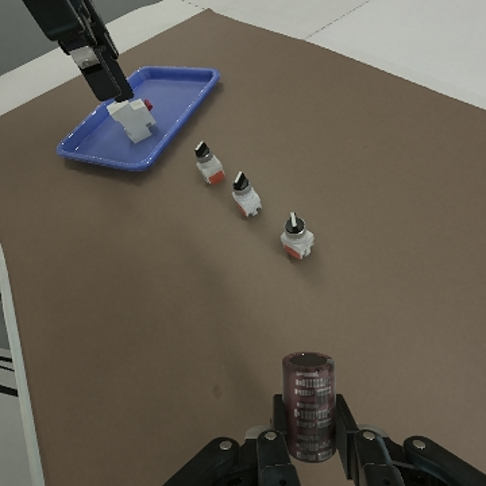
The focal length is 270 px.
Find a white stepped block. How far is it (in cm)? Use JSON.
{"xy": [135, 127], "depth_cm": 56.2}
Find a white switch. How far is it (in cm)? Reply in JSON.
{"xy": [297, 232], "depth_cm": 33.0}
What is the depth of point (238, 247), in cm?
40.7
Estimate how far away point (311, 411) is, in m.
0.137
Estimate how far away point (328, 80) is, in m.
0.588
